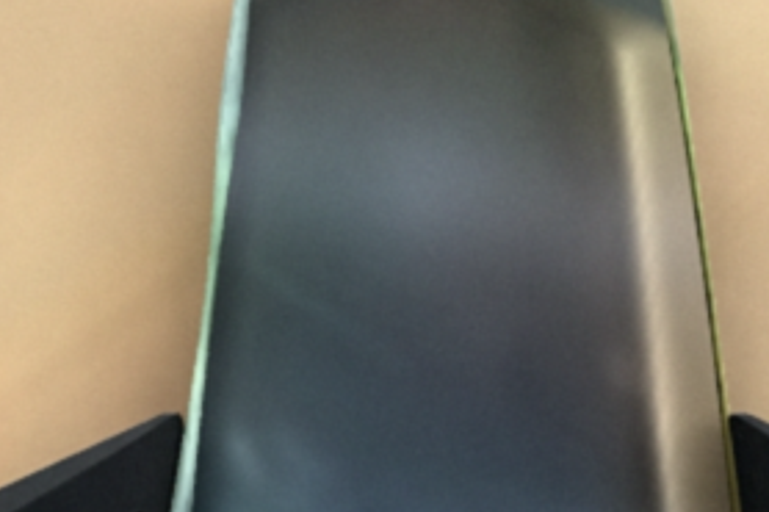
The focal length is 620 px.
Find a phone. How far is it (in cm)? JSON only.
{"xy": [526, 280], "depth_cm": 10.5}
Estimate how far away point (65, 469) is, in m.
0.074
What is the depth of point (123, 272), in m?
0.135
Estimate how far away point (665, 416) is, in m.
0.098
